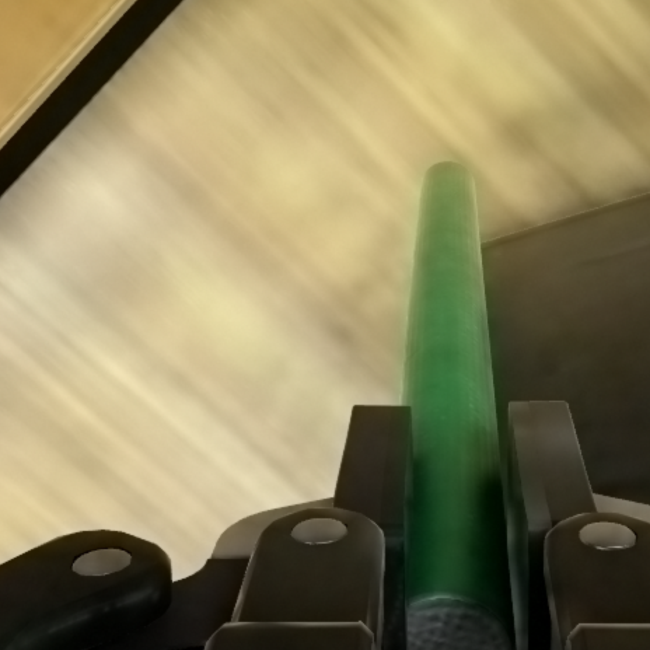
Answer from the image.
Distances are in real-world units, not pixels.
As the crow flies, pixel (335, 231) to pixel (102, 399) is 10 centimeters.
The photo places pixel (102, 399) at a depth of 39 centimeters.
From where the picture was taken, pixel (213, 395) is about 38 centimeters away.
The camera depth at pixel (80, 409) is 39 centimeters.
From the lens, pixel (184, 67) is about 34 centimeters away.
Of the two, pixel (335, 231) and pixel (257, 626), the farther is pixel (335, 231).
